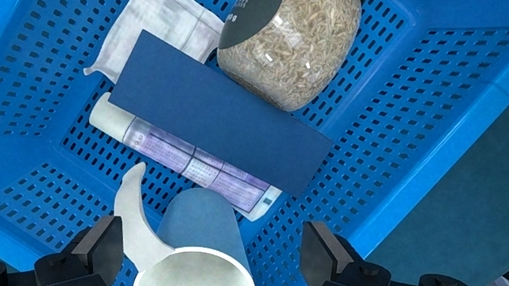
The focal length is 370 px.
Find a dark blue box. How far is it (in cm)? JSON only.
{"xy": [182, 88], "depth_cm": 26.3}
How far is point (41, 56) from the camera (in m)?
0.247
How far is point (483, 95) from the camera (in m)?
0.210
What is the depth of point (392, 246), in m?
0.345
